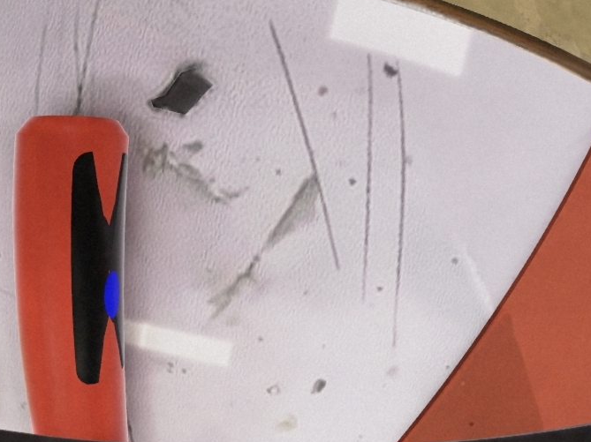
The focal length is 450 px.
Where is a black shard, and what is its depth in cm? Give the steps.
Pixel: (190, 90)
Edge pixels: (165, 110), (203, 75)
Apparent span = sqrt((203 - 165)^2 + (110 - 75)^2) = 52 px
Actual span: about 1.3 cm
Distance = focal length * actual span / apparent span = 450 * 1.3 / 52 = 11.2 cm
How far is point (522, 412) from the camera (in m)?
0.130
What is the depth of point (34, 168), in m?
0.088
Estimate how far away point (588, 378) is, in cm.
12.8
